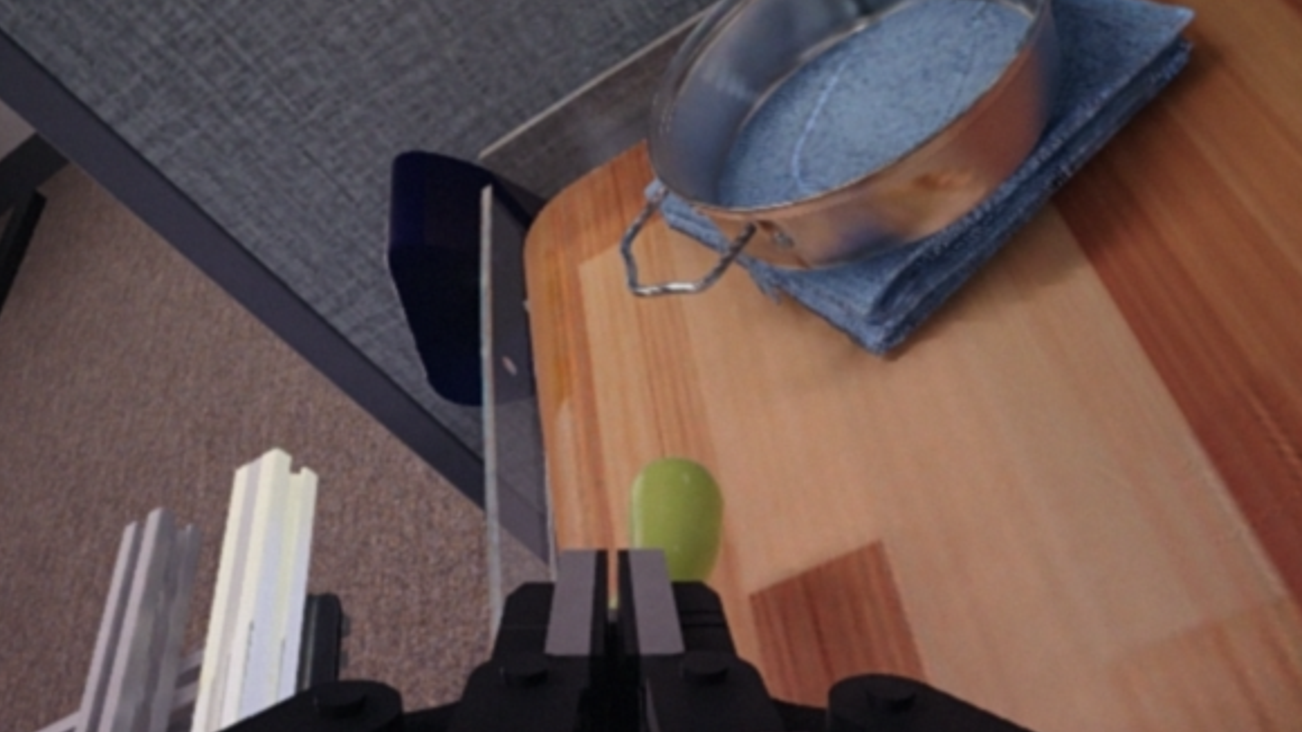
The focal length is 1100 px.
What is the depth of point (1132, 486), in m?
0.198
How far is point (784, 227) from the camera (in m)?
0.242
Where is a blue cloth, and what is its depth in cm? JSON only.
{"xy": [1094, 84], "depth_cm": 23.8}
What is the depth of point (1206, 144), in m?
0.229
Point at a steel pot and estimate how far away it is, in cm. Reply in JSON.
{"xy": [755, 32], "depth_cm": 29.3}
